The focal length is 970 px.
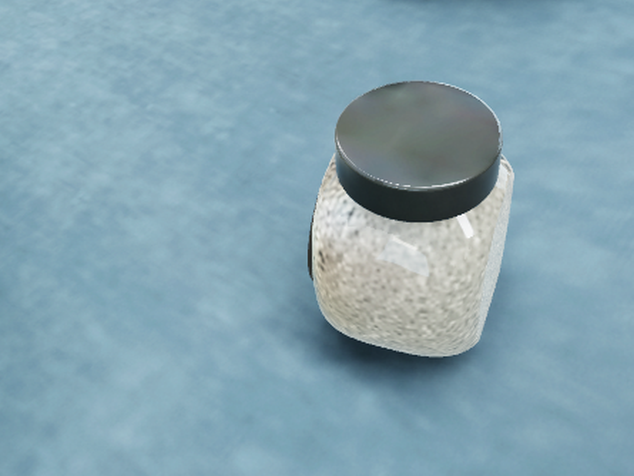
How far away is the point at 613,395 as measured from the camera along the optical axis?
0.406 m

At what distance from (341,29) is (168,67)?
0.355 feet

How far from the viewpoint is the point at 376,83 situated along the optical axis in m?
0.557

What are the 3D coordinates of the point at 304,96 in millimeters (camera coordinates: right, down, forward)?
(-7, -81, 552)

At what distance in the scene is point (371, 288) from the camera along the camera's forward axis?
37.8 centimetres

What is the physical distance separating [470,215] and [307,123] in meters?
0.185

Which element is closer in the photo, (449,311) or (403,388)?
(449,311)

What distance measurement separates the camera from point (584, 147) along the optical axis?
0.512 meters

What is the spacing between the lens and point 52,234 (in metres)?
0.485

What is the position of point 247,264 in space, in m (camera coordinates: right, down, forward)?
(-0.034, 0.013, 0.466)

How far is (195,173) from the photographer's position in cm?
51.1

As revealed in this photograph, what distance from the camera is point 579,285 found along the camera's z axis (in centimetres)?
44.8

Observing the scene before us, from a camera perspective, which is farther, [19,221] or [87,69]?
[87,69]

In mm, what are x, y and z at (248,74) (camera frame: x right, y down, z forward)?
(-40, -96, 567)

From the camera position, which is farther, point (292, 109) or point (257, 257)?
point (292, 109)

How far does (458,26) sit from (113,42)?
0.696ft

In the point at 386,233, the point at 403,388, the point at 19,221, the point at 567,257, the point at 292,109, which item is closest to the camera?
the point at 386,233

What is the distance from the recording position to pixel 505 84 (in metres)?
0.551

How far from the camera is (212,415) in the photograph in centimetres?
40.8

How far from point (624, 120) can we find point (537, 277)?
0.419 feet

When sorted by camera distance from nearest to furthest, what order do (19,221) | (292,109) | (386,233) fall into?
(386,233) < (19,221) < (292,109)

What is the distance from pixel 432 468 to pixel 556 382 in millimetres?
68

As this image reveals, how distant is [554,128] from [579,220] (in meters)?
0.069
